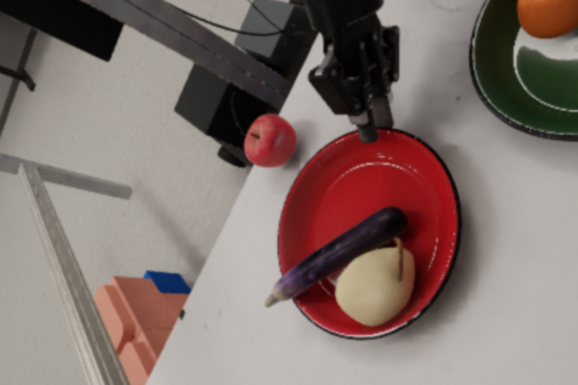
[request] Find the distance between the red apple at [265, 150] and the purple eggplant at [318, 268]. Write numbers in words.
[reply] One hundred ninety-one millimetres
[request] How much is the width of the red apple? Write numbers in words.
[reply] Seventy-five millimetres
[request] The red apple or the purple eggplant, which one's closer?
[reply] The purple eggplant
